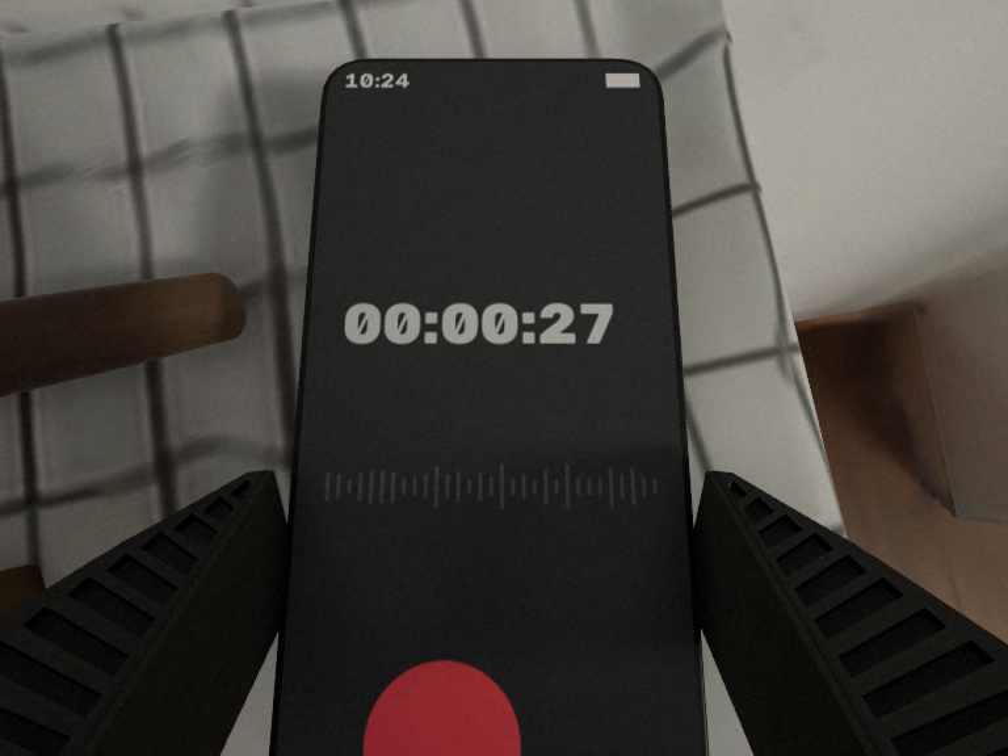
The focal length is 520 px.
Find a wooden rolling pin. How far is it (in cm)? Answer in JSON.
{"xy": [97, 344], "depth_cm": 12.9}
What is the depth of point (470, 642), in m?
0.090
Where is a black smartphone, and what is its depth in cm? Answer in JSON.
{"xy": [500, 362], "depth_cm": 10.0}
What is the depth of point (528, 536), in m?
0.093
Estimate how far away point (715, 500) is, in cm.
8.5
